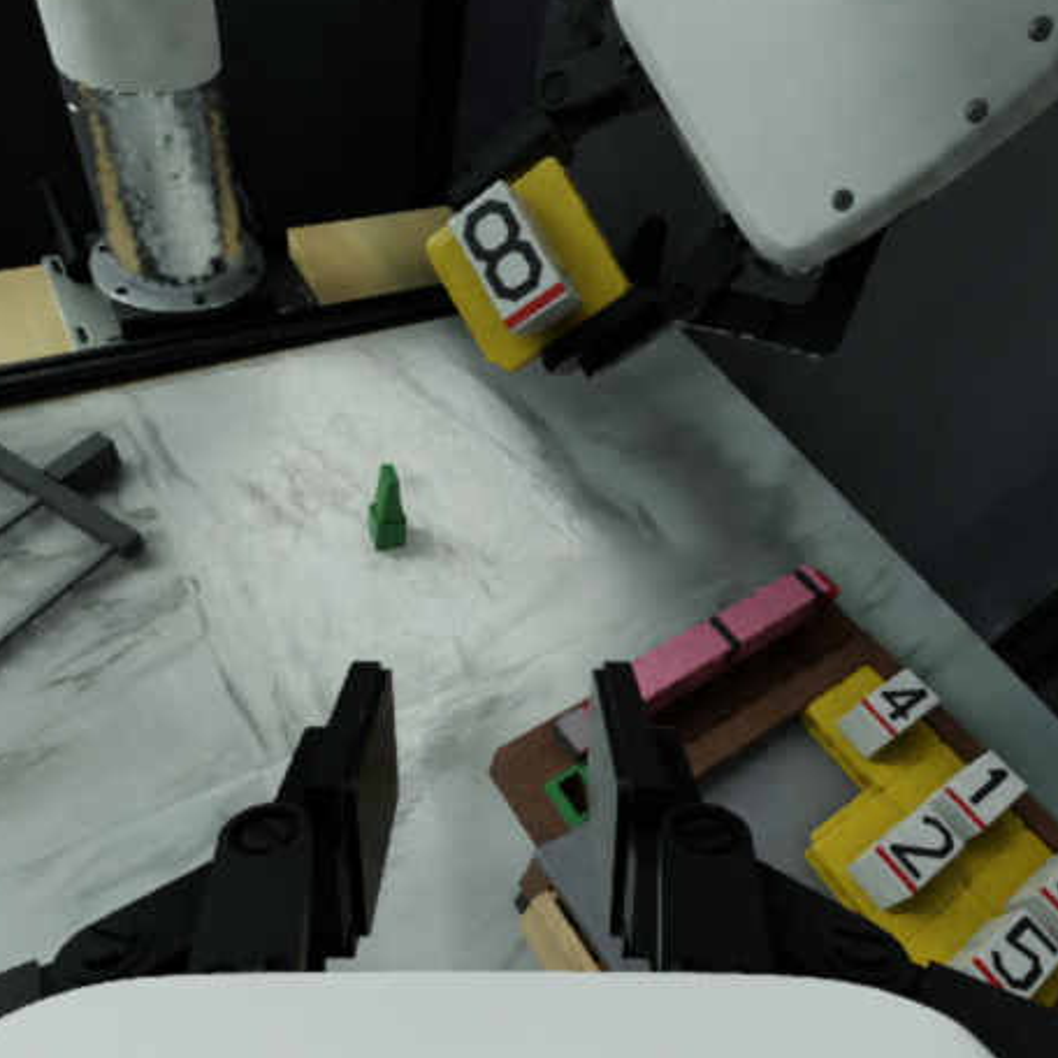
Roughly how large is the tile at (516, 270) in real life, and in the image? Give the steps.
Physical size ≈ 5.2 cm
Edge pixels: (457, 310), (593, 220)
Apparent size = √((593 − 457)² + (310 − 220)²) = 163 px
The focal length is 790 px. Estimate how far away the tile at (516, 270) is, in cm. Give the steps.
Distance from the camera = focal length × physical size / apparent size = 790 × 5.2 / 163 = 25.2 cm
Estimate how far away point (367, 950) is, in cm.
37.0
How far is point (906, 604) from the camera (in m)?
0.553
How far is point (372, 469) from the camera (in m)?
0.552
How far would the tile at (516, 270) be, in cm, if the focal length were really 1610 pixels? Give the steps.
Distance from the camera = focal length × physical size / apparent size = 1610 × 5.2 / 163 = 51.4 cm
